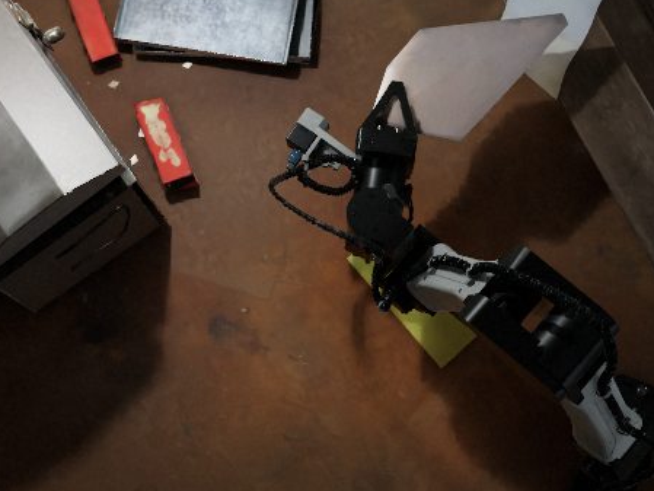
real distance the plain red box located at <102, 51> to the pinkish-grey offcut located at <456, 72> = 0.48 meters
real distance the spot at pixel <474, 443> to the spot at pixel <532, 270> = 0.41 meters
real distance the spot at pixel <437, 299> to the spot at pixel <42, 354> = 0.55 meters
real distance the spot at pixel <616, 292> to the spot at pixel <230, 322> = 0.48 meters
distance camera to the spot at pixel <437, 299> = 1.31 meters
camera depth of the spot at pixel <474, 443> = 1.52 meters
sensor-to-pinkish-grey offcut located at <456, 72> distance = 1.44 meters
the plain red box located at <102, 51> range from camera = 1.62 meters
